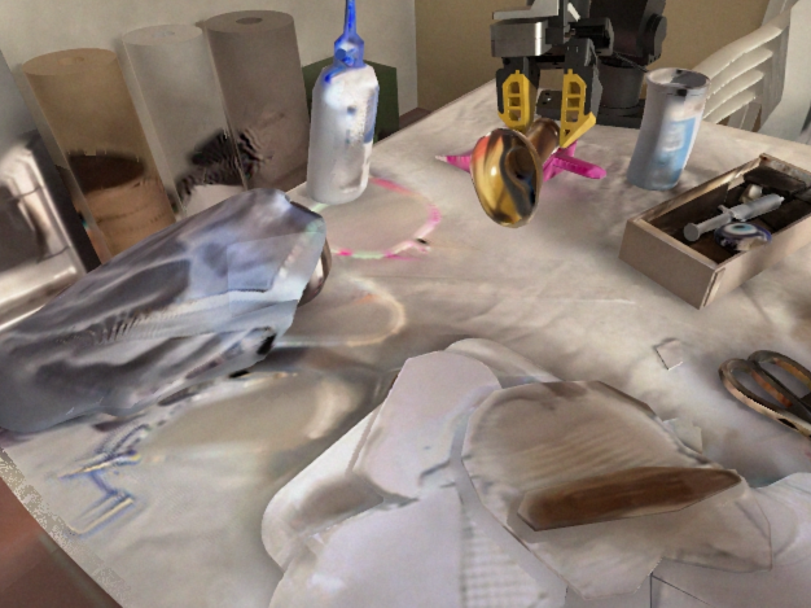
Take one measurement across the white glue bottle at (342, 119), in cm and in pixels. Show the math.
Real size ≈ 18.0 cm
Edges: (333, 204), (354, 8)
Size in pixels = sqrt((354 - 333)^2 + (204 - 8)^2) = 197 px
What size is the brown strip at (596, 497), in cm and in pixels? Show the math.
Real size ≈ 12.7 cm
Edges: (518, 509), (739, 477)
Size in pixels = sqrt((739 - 518)^2 + (509 - 477)^2) = 223 px
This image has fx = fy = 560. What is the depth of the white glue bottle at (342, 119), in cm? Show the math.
Depth = focal length * real size / size in pixels = 560 * 18.0 / 197 = 51.2 cm
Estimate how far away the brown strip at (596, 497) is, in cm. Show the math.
Depth = focal length * real size / size in pixels = 560 * 12.7 / 223 = 31.9 cm
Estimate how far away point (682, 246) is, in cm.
45.3
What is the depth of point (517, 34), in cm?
42.0
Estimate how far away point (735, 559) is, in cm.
28.1
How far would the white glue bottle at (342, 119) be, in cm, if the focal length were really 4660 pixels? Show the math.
Depth = focal length * real size / size in pixels = 4660 * 18.0 / 197 = 425.8 cm
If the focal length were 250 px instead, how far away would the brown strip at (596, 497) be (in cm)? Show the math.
Depth = focal length * real size / size in pixels = 250 * 12.7 / 223 = 14.2 cm
